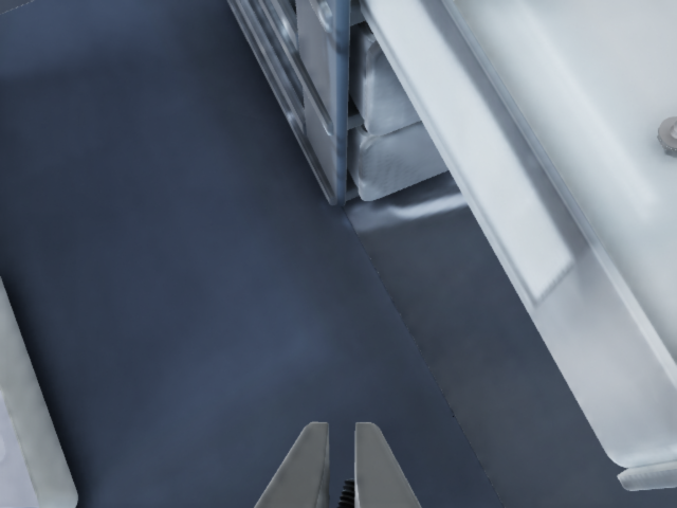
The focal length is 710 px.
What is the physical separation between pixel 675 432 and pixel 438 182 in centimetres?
16.7

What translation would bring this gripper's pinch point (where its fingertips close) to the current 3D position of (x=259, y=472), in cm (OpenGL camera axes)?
(-2.6, -3.9, -11.7)

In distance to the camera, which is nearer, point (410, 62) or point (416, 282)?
point (410, 62)

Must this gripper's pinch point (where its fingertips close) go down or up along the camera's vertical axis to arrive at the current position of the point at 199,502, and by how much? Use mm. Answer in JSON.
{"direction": "down", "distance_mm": 48}

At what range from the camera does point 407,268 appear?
0.25m

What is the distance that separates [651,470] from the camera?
115mm

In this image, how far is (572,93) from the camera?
0.15 meters

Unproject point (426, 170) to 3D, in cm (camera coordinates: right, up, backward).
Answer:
(3.1, 2.9, -24.7)

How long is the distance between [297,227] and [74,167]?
0.286 feet

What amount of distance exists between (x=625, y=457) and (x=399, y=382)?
0.12m

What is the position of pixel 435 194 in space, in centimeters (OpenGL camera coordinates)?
(3.5, 2.2, -25.9)

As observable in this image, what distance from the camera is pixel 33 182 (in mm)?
262

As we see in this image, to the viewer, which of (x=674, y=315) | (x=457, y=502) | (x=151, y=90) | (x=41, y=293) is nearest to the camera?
(x=674, y=315)

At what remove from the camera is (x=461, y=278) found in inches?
9.76

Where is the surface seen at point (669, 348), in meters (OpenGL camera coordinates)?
(0.063, -0.018, -0.135)

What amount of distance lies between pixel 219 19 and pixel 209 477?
176mm

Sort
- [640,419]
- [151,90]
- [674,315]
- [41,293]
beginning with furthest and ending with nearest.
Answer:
[151,90] > [41,293] > [674,315] > [640,419]

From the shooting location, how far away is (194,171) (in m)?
0.26

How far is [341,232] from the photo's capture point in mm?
253

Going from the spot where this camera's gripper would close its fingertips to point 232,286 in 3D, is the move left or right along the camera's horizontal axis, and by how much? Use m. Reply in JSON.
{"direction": "left", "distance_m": 0.038}

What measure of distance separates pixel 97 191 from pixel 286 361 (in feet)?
0.31

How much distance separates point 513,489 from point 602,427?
0.350 feet

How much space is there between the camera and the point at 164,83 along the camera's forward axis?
0.28m

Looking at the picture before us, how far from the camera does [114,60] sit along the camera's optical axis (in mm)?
279

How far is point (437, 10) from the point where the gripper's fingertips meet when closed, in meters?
0.08

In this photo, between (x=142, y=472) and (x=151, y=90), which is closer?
(x=142, y=472)

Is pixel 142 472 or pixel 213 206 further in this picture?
pixel 213 206
